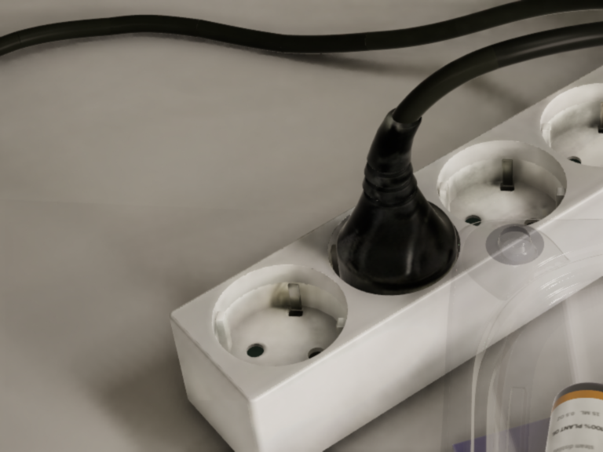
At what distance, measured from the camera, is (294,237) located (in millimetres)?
593

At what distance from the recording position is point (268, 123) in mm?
636

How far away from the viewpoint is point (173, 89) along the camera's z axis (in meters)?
0.655

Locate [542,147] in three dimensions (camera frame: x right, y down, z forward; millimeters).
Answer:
(76, -25, 553)

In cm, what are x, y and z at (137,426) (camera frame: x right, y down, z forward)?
(-5.1, 6.2, 54.1)

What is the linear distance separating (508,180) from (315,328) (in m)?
0.085

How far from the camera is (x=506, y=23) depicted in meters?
0.616

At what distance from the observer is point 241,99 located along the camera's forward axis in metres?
0.647

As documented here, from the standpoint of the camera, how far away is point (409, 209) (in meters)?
0.507

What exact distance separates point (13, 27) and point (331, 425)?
0.251m

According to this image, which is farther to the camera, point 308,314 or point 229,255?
point 229,255

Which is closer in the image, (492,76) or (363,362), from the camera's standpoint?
(363,362)

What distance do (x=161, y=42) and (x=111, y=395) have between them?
0.176 m

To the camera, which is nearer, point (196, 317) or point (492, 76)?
point (196, 317)

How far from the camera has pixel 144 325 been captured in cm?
57.1

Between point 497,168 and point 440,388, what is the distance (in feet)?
0.249

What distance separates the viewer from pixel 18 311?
0.581 m

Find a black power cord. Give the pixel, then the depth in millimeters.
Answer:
(80,30), 675 millimeters
